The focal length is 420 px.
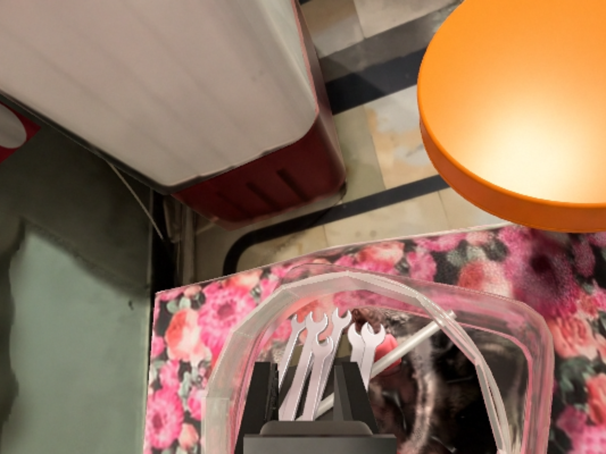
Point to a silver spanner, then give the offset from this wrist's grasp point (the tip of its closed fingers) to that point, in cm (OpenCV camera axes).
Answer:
(290, 408), offset (-0.8, 2.3, 3.9)

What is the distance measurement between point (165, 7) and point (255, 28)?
0.443 feet

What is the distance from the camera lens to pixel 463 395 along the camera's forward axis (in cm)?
26.1

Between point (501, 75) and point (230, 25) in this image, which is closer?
point (501, 75)

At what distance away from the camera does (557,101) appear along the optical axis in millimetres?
148

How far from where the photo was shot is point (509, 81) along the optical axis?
15.7cm

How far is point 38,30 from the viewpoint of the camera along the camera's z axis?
0.55 m

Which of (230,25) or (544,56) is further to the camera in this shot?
(230,25)

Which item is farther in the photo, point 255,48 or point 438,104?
point 255,48

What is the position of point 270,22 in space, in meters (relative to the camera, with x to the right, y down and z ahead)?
(-0.052, -0.324, 0.656)

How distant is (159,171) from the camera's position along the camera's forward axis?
875 mm

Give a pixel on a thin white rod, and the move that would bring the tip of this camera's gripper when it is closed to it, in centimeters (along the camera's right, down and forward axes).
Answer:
[430, 328], offset (6.2, -2.0, 3.2)

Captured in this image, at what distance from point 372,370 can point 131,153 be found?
73.5 centimetres

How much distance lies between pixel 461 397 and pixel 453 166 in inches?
6.82

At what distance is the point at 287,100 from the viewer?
759 mm

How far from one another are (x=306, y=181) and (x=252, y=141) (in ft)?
0.71

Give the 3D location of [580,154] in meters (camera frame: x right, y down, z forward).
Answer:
(0.092, -0.024, 0.139)

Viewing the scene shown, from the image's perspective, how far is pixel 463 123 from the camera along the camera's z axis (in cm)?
15.8

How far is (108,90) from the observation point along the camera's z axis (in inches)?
25.91
